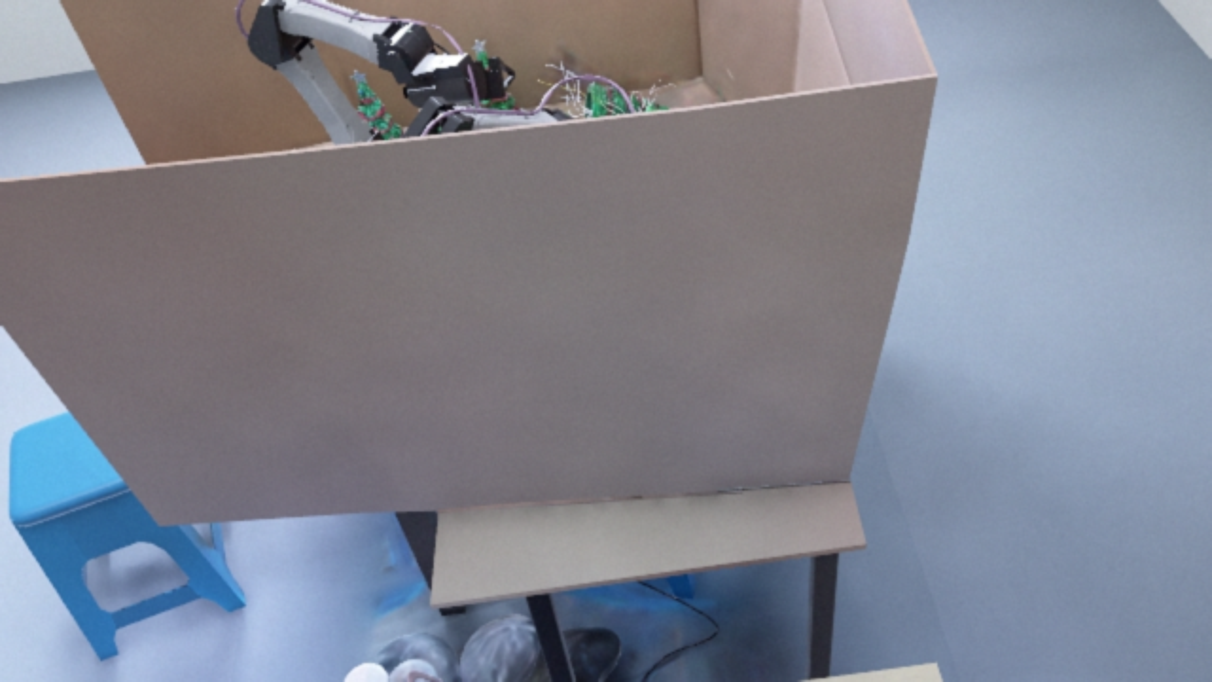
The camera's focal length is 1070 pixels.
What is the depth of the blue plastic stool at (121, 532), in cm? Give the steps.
True size ≈ 46.9 cm
Opposite edges: (48, 418), (171, 609)
Apparent size = √((171 − 48)² + (609 − 418)²) = 227 px
Distance = focal length × true size / apparent size = 1070 × 46.9 / 227 = 221.1 cm
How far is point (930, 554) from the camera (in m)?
2.235
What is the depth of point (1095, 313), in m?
2.635
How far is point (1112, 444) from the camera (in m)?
2.369
